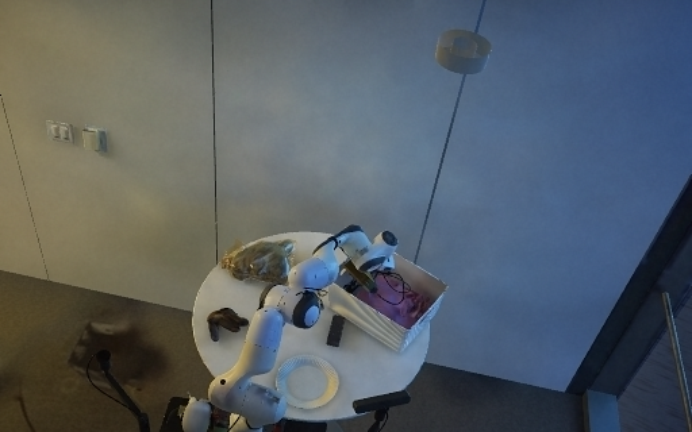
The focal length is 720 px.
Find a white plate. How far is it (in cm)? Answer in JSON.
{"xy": [303, 382], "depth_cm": 256.5}
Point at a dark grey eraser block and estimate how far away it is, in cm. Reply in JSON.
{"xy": [333, 335], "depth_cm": 270.0}
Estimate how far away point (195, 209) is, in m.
3.52
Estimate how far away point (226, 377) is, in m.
2.28
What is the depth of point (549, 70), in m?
2.68
